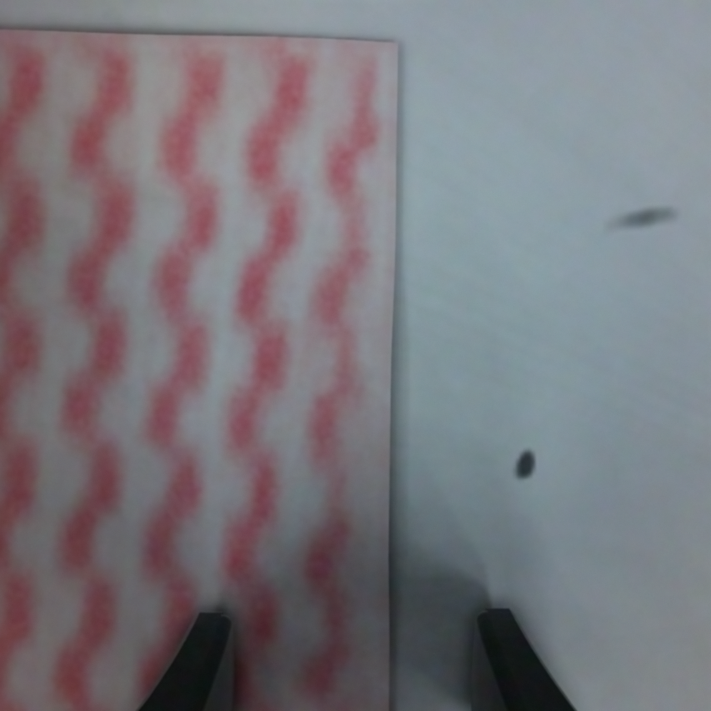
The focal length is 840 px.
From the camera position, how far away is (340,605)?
152 mm

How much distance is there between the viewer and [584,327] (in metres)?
0.155

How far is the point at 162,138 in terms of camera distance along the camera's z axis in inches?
5.99

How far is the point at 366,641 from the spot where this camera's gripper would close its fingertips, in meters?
0.003

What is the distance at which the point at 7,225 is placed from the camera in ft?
0.495

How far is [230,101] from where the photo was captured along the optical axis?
0.500ft

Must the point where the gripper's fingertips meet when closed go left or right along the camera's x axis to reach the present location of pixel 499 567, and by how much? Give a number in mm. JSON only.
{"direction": "right", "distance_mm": 27}

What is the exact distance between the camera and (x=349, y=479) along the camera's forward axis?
0.151 m

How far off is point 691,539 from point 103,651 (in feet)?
0.358

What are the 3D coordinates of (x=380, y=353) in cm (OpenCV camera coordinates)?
(0.4, 0.0, 15.1)

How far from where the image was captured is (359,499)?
0.151 m

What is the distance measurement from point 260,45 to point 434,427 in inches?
3.01

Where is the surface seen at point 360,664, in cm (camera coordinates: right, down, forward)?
(0.1, 5.6, 15.2)

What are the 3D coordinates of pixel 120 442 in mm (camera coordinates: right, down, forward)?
(-42, 16, 152)

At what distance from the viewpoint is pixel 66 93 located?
0.152m

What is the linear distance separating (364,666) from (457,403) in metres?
0.051

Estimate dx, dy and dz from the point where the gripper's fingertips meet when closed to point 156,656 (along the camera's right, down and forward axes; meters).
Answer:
(-0.036, 0.001, 0.001)

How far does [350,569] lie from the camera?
15.1 centimetres

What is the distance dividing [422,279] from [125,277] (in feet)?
0.178

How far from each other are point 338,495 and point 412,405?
0.021m

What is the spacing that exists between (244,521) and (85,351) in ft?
0.138
